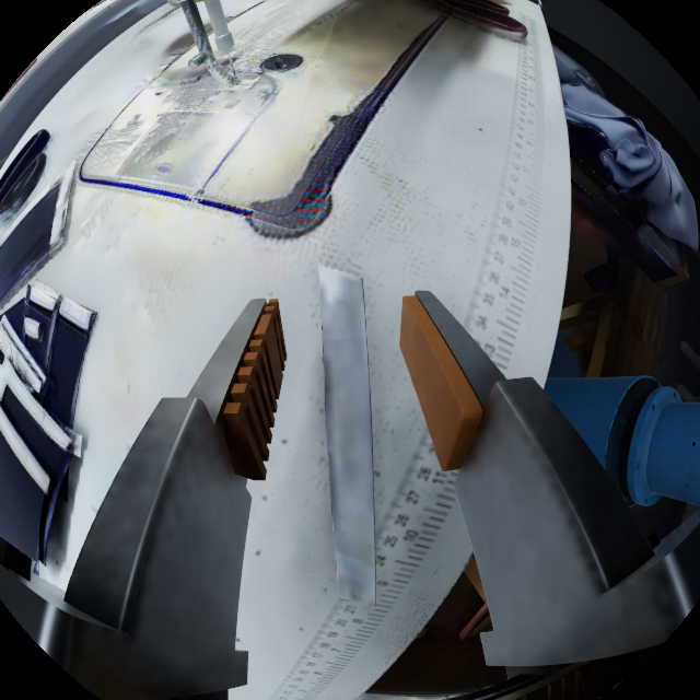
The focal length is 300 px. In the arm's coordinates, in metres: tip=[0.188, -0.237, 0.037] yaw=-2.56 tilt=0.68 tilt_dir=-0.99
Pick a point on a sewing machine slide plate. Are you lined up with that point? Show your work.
Sewing machine slide plate: pixel (196, 151)
Where the gripper would land if lowered straight down: (342, 339)
Error right in the picture ≈ -0.067 m
Error up in the picture ≈ 0.098 m
Picture right, in the arm's axes = (cos(yaw), sin(yaw)) = (cos(-2.56), sin(-2.56)) = (-0.836, -0.549)
Picture up, in the arm's axes = (-sin(yaw), cos(yaw)) = (0.549, -0.836)
Move = error right · picture right + error up · picture up = -0.067 · (-0.836, -0.549) + 0.098 · (0.549, -0.836) = (0.110, -0.045) m
Target = tip + move = (0.188, -0.237) + (0.110, -0.045) = (0.298, -0.282) m
Length of the move = √(0.110² + (-0.045)²) = 0.119 m
Lined up (within 0.02 m)? 0.119 ≥ 0.02, so no
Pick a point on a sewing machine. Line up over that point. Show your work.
Sewing machine: pixel (253, 54)
Where the gripper would land if lowered straight down: (342, 339)
Error right in the picture ≈ -0.051 m
Error up in the picture ≈ 0.199 m
Picture right, in the arm's axes = (cos(yaw), sin(yaw)) = (cos(-2.56), sin(-2.56)) = (-0.836, -0.549)
Picture up, in the arm's axes = (-sin(yaw), cos(yaw)) = (0.549, -0.836)
Move = error right · picture right + error up · picture up = -0.051 · (-0.836, -0.549) + 0.199 · (0.549, -0.836) = (0.152, -0.138) m
Target = tip + move = (0.188, -0.237) + (0.152, -0.138) = (0.340, -0.375) m
Length of the move = √(0.152² + (-0.138)²) = 0.205 m
Lined up before the move (within 0.02 m)? 0.205 ≥ 0.02, so no
